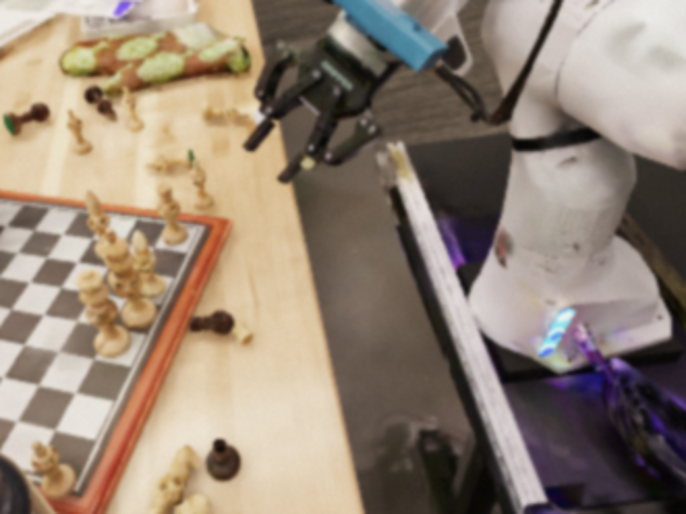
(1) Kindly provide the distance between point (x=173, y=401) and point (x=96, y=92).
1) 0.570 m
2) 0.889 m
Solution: 1
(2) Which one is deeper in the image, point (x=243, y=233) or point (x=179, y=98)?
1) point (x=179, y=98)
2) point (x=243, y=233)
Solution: 1
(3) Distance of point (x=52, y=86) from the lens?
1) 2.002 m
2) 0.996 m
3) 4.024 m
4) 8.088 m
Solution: 2
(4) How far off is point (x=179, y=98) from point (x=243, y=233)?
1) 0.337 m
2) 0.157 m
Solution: 1
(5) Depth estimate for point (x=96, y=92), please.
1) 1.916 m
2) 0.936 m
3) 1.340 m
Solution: 2
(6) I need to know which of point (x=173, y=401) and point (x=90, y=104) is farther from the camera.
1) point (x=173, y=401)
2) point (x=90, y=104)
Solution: 2
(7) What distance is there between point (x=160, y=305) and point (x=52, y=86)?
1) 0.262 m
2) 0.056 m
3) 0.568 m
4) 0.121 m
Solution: 3
